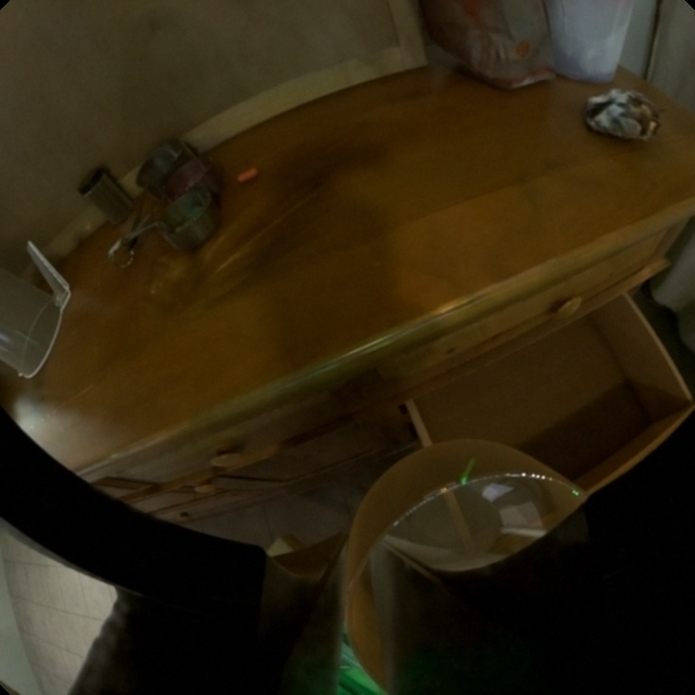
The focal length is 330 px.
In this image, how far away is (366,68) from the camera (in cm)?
35.5

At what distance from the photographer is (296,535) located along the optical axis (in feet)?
3.196

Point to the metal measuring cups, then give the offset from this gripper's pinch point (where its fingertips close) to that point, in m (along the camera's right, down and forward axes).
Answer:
(166, 164), offset (-0.263, -0.323, 0.287)

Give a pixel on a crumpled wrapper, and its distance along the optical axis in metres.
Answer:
(642, 122), 0.192 metres

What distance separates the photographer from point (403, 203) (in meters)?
0.254

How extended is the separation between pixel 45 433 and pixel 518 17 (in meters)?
0.733

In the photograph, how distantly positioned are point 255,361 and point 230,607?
211 millimetres

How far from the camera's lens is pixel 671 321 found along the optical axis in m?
0.875

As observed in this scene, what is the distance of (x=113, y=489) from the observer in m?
0.437

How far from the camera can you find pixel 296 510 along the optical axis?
3.309 ft

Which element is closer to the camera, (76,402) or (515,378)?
(76,402)

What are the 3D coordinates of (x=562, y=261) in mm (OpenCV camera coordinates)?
(156, -63, 202)

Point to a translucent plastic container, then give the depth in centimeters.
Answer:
(34, 307), 30.1 centimeters

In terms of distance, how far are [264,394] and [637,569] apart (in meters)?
0.223

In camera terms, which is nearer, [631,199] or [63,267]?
[631,199]

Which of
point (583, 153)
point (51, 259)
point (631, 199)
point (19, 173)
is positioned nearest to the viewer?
point (631, 199)

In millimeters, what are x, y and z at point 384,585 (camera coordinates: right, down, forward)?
(8, 53, 60)

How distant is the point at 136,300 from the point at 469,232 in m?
0.321

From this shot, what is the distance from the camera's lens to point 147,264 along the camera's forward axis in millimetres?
318

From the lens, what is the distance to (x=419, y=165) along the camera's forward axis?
0.269 meters
